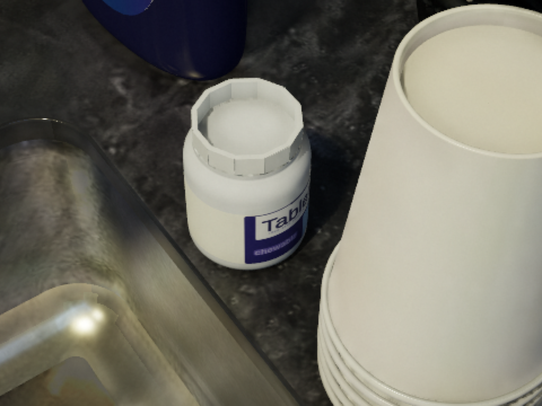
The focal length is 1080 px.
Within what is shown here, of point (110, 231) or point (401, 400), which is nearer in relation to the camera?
point (401, 400)

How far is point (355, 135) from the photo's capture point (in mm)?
469

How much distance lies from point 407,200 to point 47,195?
10.35 inches

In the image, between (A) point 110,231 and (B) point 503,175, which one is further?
(A) point 110,231

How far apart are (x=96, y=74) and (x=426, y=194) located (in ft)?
0.79

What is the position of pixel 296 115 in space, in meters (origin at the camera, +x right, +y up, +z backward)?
(0.009, 0.032, -0.389)

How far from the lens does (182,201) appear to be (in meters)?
0.45

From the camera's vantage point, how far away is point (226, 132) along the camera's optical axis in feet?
1.30

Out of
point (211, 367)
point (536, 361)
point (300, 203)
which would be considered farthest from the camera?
point (211, 367)

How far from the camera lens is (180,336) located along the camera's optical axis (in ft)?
1.68

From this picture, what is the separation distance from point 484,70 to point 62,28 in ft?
0.88

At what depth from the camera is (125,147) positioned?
46.4 centimetres

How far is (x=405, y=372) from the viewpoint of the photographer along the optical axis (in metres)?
0.34

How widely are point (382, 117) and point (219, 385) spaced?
22.6 cm

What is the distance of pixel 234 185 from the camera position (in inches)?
15.15

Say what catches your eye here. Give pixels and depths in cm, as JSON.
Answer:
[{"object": "small white pill bottle", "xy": [256, 147], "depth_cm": 39.1}, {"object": "white stacked cups", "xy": [512, 197], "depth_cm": 28.0}]

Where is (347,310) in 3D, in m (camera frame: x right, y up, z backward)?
(0.025, -0.035, -0.349)

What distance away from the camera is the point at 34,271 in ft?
1.82
